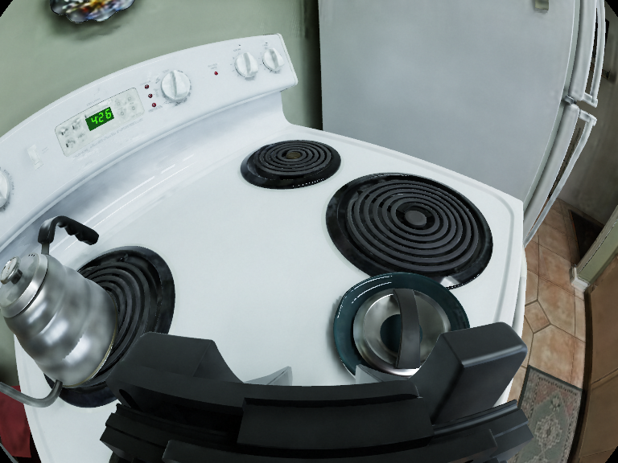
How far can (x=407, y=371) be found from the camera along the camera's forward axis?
181mm

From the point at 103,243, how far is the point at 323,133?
509 mm

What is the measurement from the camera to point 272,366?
210 millimetres

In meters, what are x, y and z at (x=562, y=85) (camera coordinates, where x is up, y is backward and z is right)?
(0.320, -0.304, 0.554)

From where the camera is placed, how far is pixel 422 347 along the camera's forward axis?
0.674ft

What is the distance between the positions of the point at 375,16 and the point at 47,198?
0.795 meters

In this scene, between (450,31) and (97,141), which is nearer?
(97,141)

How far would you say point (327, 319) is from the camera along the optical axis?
0.244 m

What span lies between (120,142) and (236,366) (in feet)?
1.165

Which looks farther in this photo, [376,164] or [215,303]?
[376,164]

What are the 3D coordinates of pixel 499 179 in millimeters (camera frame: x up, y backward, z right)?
(137, -547, 502)

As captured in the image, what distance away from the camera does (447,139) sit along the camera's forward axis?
59.1 cm

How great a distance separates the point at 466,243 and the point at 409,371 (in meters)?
0.189

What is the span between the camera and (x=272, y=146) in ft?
1.649

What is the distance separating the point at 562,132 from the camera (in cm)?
35.9

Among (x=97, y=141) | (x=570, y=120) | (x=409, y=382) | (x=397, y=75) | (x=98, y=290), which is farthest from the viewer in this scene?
(x=397, y=75)

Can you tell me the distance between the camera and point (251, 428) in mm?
30
